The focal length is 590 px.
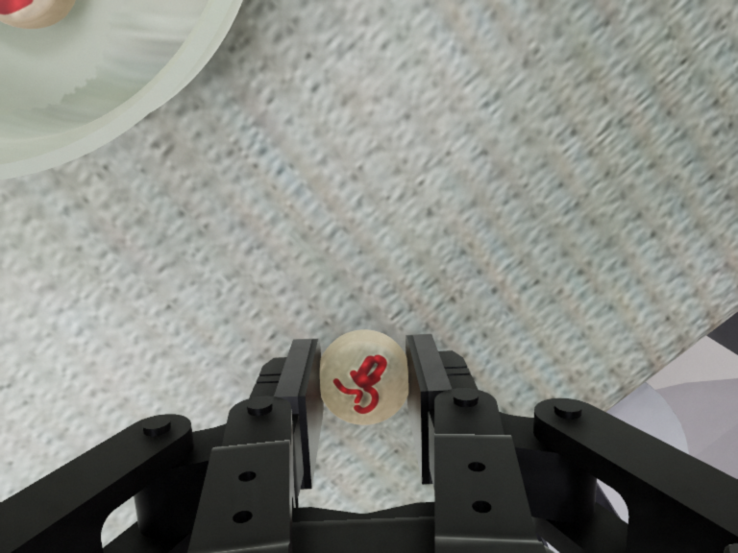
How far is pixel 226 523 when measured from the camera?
74mm

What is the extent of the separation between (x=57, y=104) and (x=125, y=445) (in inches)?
3.66

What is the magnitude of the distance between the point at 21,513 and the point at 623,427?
0.097 meters

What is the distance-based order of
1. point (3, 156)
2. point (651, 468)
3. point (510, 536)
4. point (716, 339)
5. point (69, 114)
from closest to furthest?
point (510, 536) < point (651, 468) < point (3, 156) < point (69, 114) < point (716, 339)

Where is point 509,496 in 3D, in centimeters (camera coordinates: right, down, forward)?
(1.8, 2.9, 7.7)

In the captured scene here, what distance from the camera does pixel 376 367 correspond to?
15.2cm

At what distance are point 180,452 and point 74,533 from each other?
0.022m

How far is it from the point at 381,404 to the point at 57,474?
0.080m

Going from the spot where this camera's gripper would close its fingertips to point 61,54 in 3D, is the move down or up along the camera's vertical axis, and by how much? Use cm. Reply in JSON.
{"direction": "up", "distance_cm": 8.5}

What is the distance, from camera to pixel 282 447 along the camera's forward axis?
9.1 cm

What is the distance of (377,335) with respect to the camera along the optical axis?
15.5 centimetres

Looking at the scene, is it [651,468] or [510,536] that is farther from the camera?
[651,468]

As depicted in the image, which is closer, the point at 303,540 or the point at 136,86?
the point at 303,540

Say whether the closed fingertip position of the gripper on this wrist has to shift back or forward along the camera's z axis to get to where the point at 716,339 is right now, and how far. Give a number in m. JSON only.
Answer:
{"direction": "forward", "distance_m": 0.376}

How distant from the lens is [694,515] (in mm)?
81

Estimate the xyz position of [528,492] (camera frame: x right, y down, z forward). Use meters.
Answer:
(0.030, 0.040, 0.108)

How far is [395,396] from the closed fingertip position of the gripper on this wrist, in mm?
9

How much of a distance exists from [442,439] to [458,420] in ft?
0.053

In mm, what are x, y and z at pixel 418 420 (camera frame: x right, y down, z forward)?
(11, 32, 129)

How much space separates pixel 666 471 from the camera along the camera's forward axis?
3.53 inches

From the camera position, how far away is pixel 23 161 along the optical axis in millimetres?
108

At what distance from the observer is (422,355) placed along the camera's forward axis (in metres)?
0.140

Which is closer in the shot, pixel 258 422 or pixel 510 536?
pixel 510 536

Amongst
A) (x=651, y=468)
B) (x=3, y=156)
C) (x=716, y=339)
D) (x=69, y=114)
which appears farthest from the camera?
(x=716, y=339)

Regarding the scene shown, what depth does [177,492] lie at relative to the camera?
106mm

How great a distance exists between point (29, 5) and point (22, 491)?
0.110 meters

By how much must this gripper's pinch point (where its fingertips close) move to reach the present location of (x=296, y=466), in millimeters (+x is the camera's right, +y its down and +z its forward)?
(-13, 10, -37)
